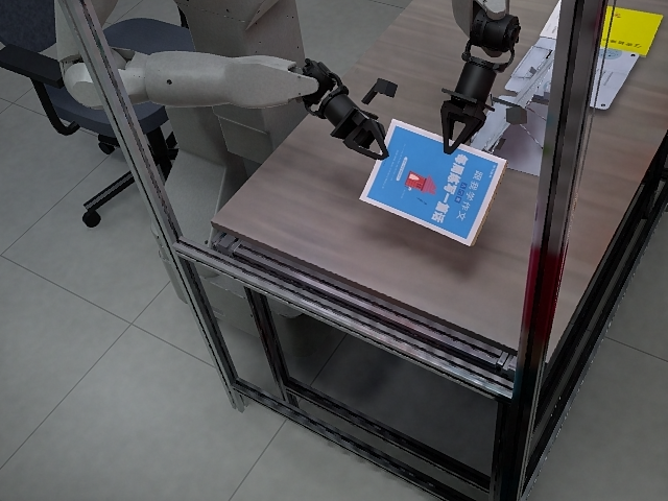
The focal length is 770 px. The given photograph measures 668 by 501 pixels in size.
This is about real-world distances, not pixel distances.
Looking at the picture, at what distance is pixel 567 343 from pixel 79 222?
5.426 feet

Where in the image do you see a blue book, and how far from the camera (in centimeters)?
[413, 181], 136.0 centimeters

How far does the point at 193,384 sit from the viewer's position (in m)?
2.17

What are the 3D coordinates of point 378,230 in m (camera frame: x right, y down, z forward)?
(0.084, -0.039, 1.467)

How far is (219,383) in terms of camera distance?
216.8 centimetres

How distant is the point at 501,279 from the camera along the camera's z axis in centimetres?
136.0

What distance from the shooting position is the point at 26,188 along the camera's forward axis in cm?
279.5

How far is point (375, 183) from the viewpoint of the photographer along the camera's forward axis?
1389mm

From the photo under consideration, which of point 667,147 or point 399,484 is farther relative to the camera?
point 667,147

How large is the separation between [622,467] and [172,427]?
3.808 feet

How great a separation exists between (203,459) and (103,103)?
1.07 meters

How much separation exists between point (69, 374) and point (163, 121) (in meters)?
0.79

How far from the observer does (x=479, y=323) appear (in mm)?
1306

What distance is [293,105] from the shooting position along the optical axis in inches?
70.35

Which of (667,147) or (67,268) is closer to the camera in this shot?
(667,147)

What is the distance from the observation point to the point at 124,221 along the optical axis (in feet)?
8.62

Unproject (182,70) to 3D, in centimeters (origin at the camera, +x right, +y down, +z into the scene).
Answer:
(-28.4, -33.7, 144.6)

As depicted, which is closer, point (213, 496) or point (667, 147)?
point (213, 496)
